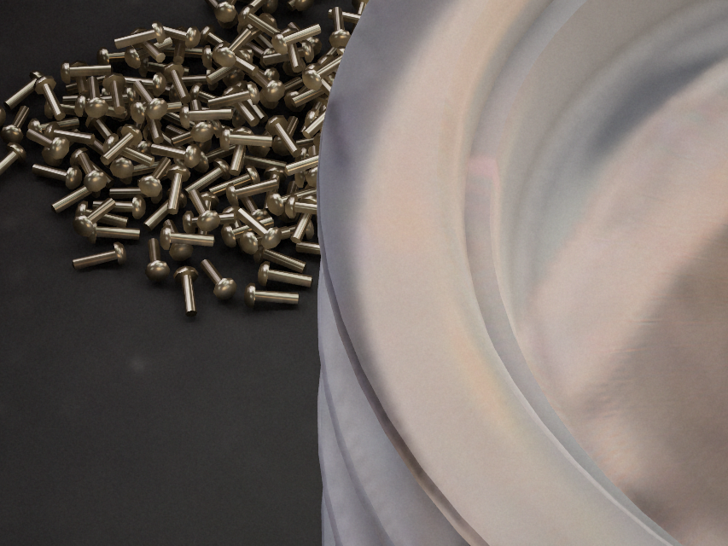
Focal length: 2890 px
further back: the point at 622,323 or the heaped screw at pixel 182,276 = The heaped screw at pixel 182,276
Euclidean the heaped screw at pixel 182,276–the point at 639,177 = 9 inches
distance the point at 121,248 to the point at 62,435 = 2 inches
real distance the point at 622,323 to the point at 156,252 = 10 inches
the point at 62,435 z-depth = 22 inches
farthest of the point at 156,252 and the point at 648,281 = The point at 156,252
